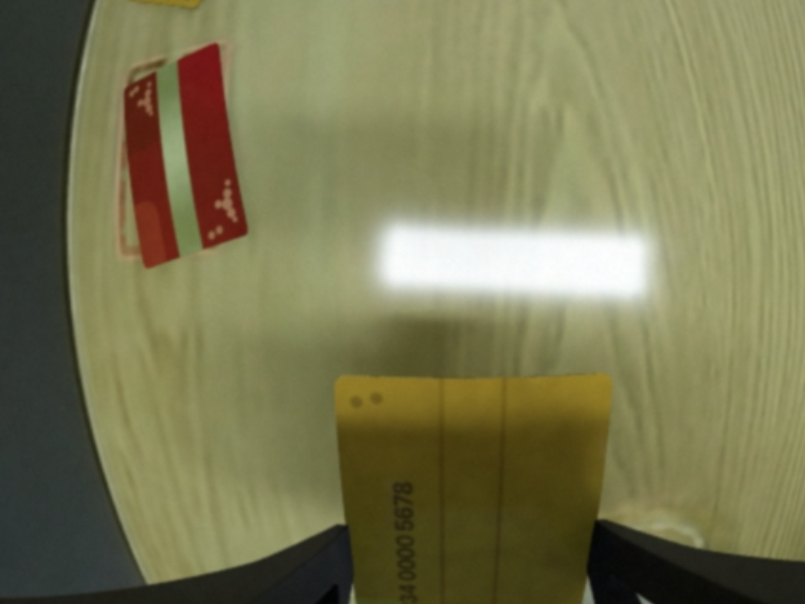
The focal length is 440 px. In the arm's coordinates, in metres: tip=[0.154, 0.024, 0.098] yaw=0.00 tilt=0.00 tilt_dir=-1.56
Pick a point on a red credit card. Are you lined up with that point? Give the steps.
Red credit card: at (205, 185)
Spot straight below the gripper: (462, 427)
Error right in the picture ≈ -0.103 m
Error up in the picture ≈ 0.092 m
Picture right, in the arm's axes = (cos(yaw), sin(yaw)) = (cos(0.00), sin(0.00)) = (1.000, 0.000)
Picture up, in the arm's axes = (-sin(yaw), cos(yaw)) = (0.000, 1.000)
Move = error right × picture right + error up × picture up = -0.103 × (1.000, 0.000) + 0.092 × (0.000, 1.000) = (-0.103, 0.092) m
New position = tip + move = (0.154, 0.024) + (-0.103, 0.092) = (0.051, 0.116) m
Distance to move = √((-0.103)² + 0.092²) = 0.138 m
Lined up (within 0.02 m)? 0.138 ≥ 0.02, so no
